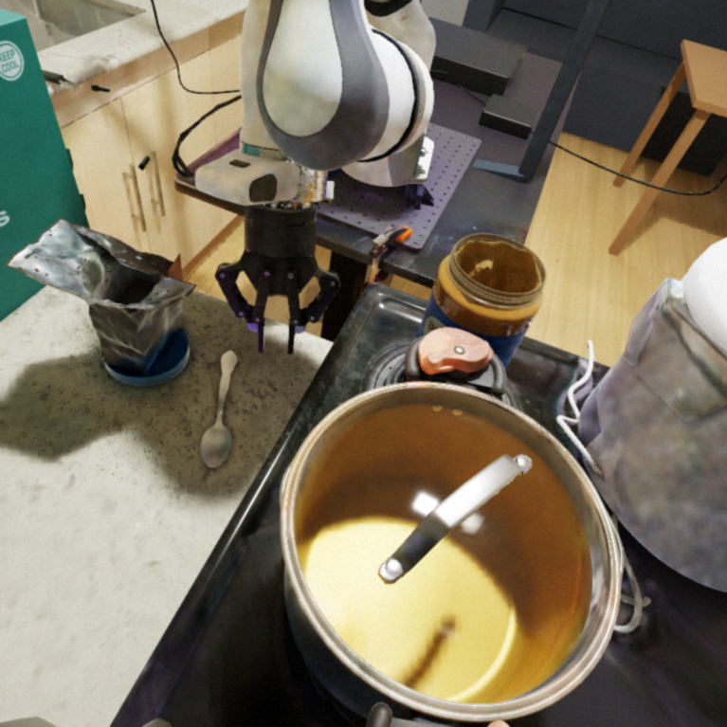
(1) From where the camera is, is point (190, 37) the more distant one compared to point (615, 473)? (Y/N)
Solution: Y.
(2) What's the distance to the silver spoon @ (217, 447) from the camera position (cm)?
Solution: 56.2 centimeters.
(3) How far does the camera sit from the foil pouch @ (127, 312) (cm)?
Solution: 51.3 centimeters.
(4) how far apart point (190, 37) and point (249, 123)
Measure in cm.
Solution: 120.6 centimeters.
(5) how far away is point (3, 286) from the camera in this shot
Measure in cm.
Solution: 61.1 centimeters.
